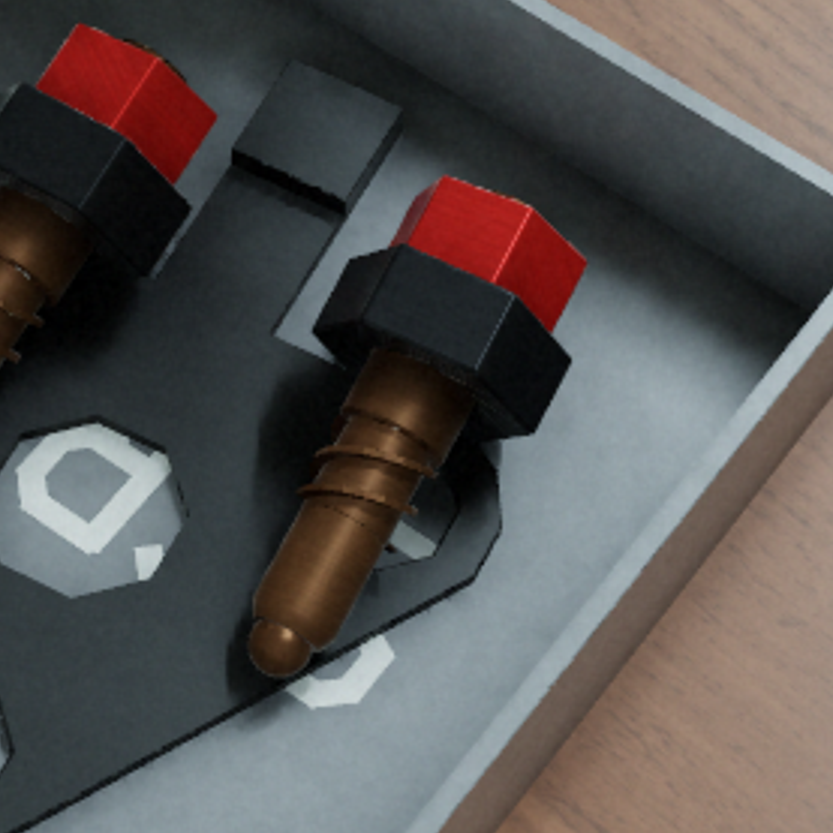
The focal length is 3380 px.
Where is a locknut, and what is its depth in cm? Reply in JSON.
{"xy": [118, 103], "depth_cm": 58.7}
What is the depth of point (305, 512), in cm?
57.2
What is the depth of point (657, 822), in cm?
57.4
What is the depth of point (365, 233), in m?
0.62
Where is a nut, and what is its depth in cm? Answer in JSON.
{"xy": [371, 290], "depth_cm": 57.2}
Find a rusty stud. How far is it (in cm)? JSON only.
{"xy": [305, 575], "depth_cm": 56.6}
